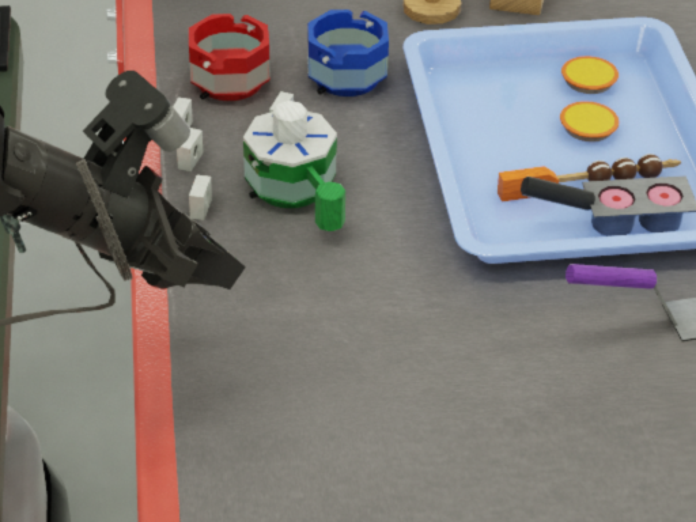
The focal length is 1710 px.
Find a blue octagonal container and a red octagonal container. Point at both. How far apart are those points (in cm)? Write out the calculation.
Blue octagonal container: at (340, 37), depth ≈ 167.0 cm
Red octagonal container: at (222, 57), depth ≈ 166.1 cm
Gap in the image plane ≈ 11.7 cm
Depth gap = 167.0 - 166.1 = 0.9 cm
Distance = √(gap in the image plane² + depth gap²) = √(11.7² + 0.9²) = 11.7 cm
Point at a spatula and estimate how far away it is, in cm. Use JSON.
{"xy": [685, 321], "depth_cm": 139.6}
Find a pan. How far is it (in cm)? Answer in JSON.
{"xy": [658, 220], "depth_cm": 146.9}
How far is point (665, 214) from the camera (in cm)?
146.2
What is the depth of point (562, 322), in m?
1.399
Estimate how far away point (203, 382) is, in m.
1.349
